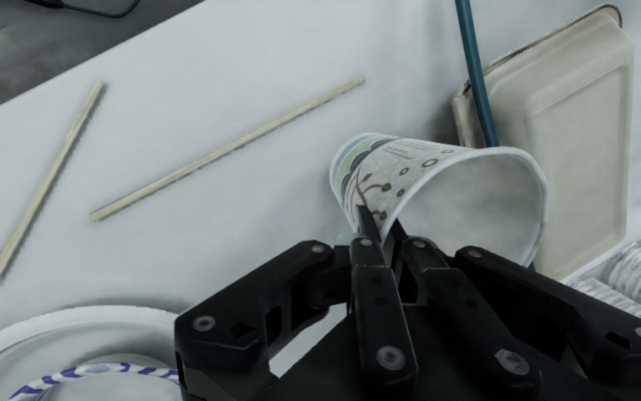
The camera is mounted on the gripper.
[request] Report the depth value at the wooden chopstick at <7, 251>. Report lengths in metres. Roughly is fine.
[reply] Around 0.22 m
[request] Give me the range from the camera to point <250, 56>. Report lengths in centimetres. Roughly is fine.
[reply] Around 23 cm
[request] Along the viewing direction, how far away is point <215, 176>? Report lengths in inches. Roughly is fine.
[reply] Around 10 in
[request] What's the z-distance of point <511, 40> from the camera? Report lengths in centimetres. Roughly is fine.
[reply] Around 29 cm
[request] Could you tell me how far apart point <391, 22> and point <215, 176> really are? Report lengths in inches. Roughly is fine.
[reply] Around 7 in
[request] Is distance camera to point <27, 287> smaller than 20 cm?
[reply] No
